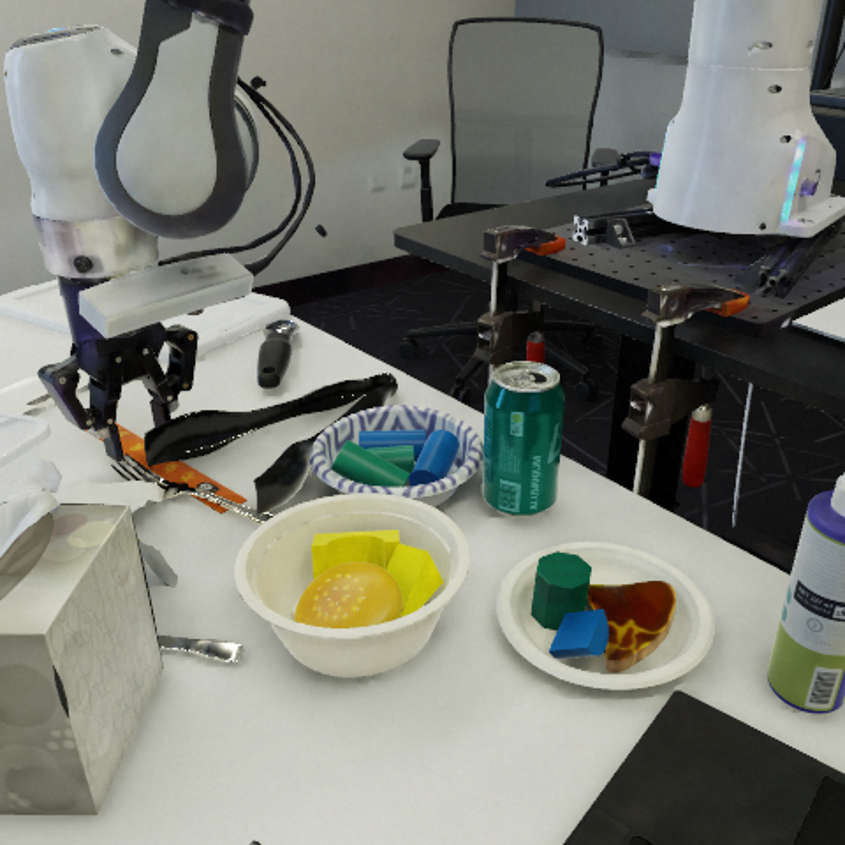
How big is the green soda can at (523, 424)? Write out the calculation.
Actual size ≈ 12.9 cm
Edge pixels: (521, 517), (525, 361)
Apparent size = √((525 − 521)² + (517 − 361)²) = 156 px
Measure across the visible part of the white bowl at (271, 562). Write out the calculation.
Actual size ≈ 14.3 cm
Edge pixels: (281, 641), (431, 505)
Apparent size = √((431 − 281)² + (641 − 505)²) = 202 px
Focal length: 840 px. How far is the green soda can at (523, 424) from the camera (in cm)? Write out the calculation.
Depth = focal length × actual size ÷ apparent size = 840 × 12.9 ÷ 156 = 69.5 cm
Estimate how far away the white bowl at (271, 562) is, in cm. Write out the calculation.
Depth = focal length × actual size ÷ apparent size = 840 × 14.3 ÷ 202 = 59.5 cm
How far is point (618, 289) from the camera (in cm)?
77.8
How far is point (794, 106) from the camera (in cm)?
75.8
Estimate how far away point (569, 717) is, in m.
0.53
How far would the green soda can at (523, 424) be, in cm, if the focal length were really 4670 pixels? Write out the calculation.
Depth = focal length × actual size ÷ apparent size = 4670 × 12.9 ÷ 156 = 386.2 cm
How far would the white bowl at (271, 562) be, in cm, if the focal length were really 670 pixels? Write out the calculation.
Depth = focal length × actual size ÷ apparent size = 670 × 14.3 ÷ 202 = 47.4 cm
